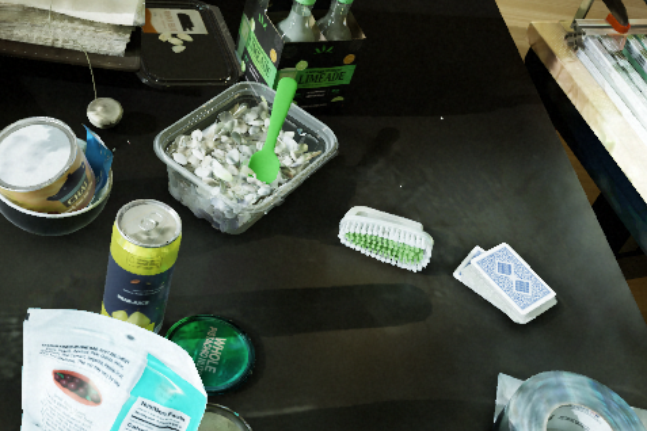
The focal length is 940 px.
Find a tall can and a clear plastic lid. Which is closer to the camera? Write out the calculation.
Tall can: pixel (147, 274), depth ≈ 80.7 cm
Clear plastic lid: pixel (191, 15), depth ≈ 124.1 cm
Compare the depths: 80.7 < 124.1
Closer to the camera: tall can
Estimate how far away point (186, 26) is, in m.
1.222
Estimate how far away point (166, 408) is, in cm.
68.2
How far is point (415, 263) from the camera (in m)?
1.051
